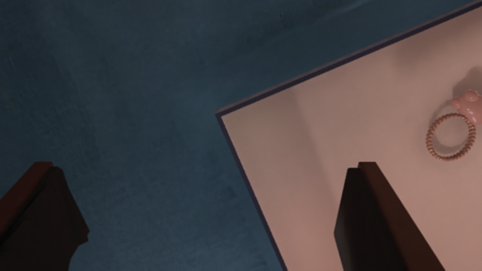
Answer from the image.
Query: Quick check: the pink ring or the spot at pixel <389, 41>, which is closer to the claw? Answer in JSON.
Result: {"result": "spot at pixel <389, 41>"}
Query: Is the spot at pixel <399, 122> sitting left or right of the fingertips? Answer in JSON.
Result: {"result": "right"}
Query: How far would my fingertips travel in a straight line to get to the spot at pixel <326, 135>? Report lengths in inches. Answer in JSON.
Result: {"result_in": 3.0}
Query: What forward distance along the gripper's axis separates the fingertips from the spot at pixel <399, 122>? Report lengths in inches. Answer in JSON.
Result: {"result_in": 2.5}
